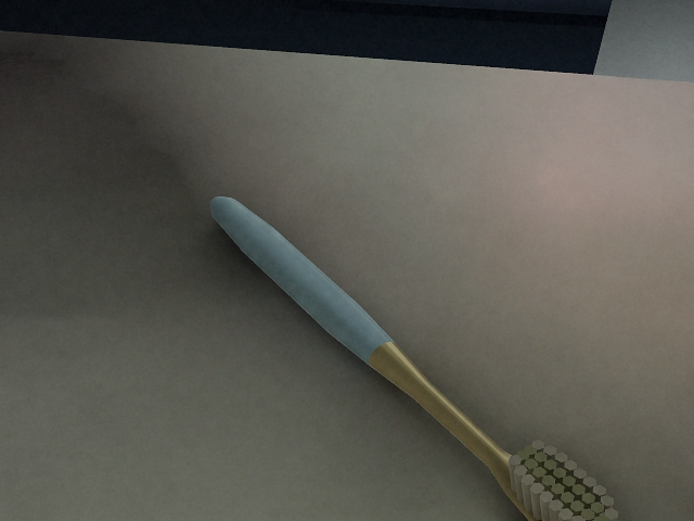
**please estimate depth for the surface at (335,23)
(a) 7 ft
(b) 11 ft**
(a)

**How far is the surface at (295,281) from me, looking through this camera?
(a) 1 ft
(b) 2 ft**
(a)

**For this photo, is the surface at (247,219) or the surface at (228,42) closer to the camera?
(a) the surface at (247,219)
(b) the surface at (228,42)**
(a)

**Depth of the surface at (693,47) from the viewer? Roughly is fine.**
3 ft

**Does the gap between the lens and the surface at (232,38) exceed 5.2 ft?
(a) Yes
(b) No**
(a)

